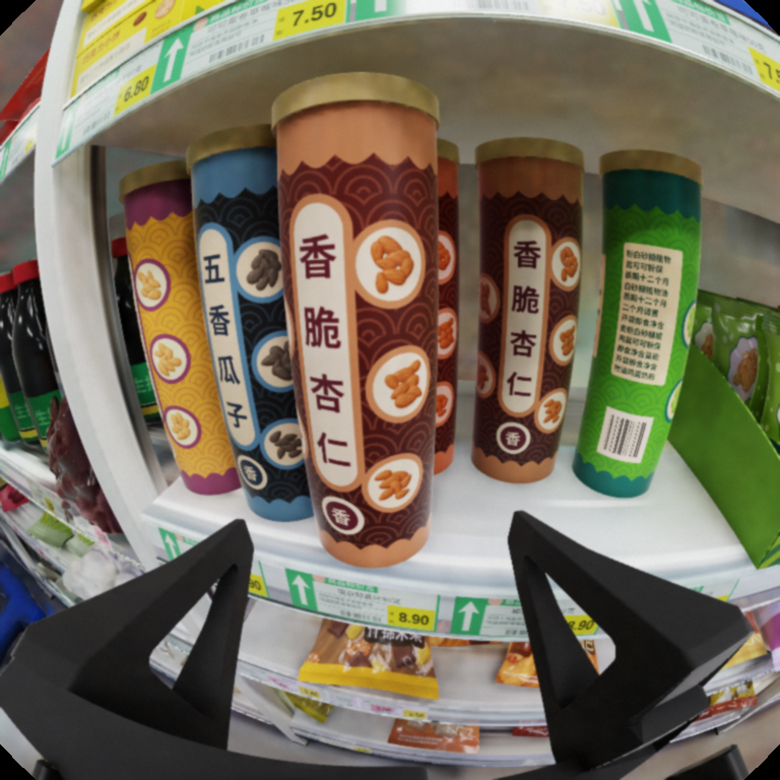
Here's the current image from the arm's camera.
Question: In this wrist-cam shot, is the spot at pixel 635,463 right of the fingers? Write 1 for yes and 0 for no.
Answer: 1

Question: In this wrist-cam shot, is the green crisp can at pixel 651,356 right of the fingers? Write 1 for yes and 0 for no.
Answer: 1

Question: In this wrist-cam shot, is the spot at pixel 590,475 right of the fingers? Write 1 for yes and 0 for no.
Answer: 1

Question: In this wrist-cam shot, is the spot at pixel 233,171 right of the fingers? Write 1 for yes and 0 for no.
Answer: 0

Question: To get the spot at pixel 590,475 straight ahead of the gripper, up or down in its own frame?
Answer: down

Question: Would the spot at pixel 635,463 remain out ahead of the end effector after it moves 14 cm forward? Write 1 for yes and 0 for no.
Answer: 0

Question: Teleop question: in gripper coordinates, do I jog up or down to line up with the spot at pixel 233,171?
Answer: up

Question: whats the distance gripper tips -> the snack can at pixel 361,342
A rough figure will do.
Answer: approx. 7 cm

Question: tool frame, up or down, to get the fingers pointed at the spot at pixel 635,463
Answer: down

